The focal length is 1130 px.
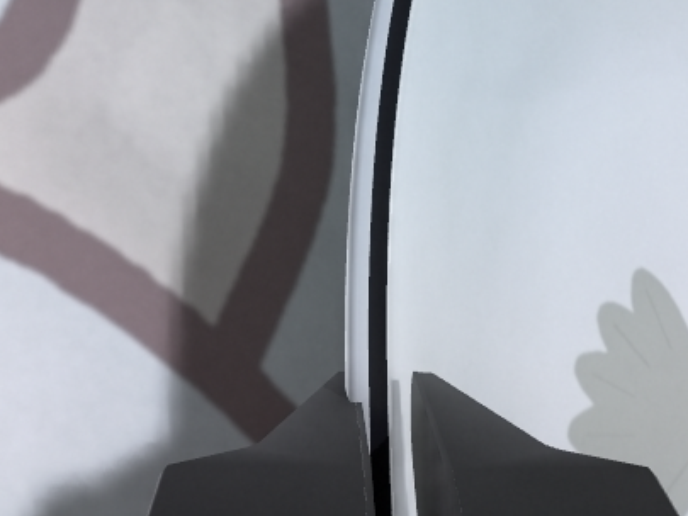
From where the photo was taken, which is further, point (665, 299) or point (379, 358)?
point (665, 299)

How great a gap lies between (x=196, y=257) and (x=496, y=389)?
0.209 feet

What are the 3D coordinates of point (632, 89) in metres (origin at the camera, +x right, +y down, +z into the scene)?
(0.039, -0.023, 0.152)

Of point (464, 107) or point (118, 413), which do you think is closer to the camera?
point (464, 107)

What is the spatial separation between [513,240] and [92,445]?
0.230 ft

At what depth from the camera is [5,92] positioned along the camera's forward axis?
166mm

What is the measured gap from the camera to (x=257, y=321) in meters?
0.182

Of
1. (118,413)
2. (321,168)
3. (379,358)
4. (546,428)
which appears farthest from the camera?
(321,168)

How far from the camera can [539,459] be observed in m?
0.071

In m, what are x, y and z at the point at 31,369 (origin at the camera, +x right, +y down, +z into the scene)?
(-0.045, 0.016, 0.162)

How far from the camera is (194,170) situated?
0.180m

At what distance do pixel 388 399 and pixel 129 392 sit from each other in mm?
89

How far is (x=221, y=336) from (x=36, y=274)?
0.031 meters

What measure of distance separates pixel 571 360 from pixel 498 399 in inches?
0.54

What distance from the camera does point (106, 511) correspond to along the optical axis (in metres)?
0.165

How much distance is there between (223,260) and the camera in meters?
0.180

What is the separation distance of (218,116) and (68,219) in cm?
3.1

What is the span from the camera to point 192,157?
180 millimetres

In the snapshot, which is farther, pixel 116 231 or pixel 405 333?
pixel 116 231

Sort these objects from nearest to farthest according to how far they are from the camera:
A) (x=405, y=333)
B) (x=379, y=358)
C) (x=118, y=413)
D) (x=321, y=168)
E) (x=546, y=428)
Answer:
(x=379, y=358), (x=405, y=333), (x=546, y=428), (x=118, y=413), (x=321, y=168)

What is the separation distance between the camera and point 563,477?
67 millimetres

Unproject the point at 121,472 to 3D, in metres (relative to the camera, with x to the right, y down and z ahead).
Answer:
(-0.033, 0.031, 0.167)

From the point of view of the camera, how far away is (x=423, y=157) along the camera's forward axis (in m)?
0.118
